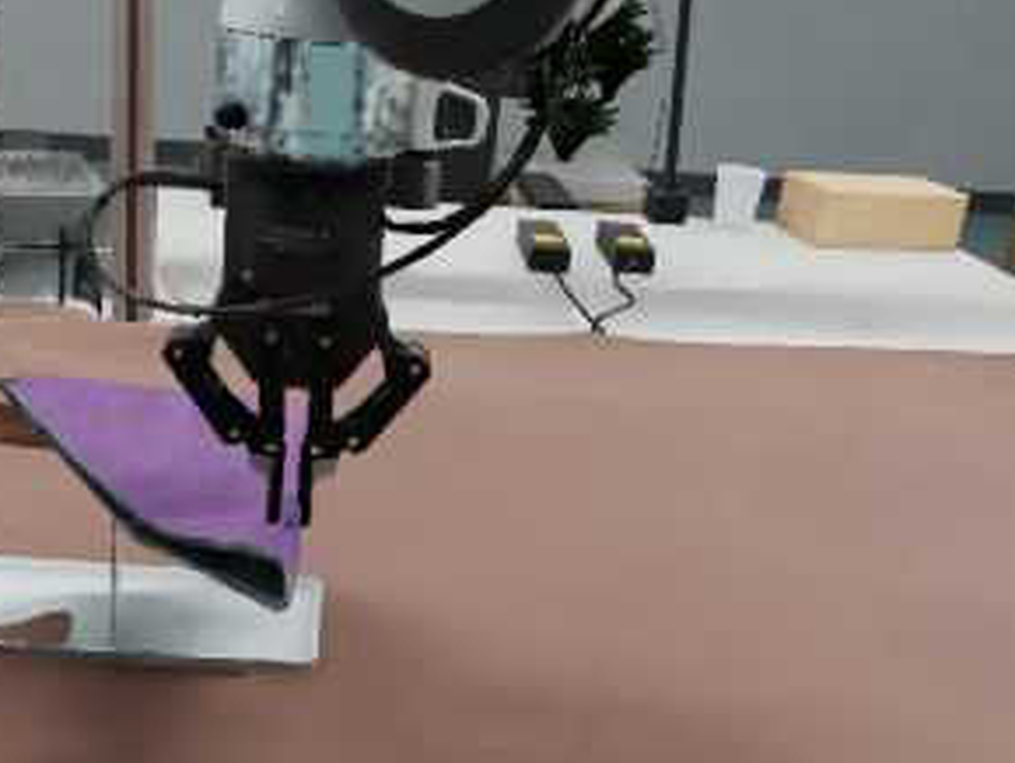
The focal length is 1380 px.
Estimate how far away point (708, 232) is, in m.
2.014
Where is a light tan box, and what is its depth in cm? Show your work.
Location: (817, 215)
Opposite edges: (777, 207), (962, 216)
Size in the image = sqrt((962 - 777)^2 + (216 - 207)^2) = 185 px
Physical size ≈ 26.5 cm
Distance = focal length * physical size / size in the image = 1380 * 26.5 / 185 = 197.7 cm
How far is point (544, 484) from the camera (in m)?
1.096
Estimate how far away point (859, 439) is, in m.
1.260
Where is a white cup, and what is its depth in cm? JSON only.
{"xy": [747, 187], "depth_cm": 199.6}
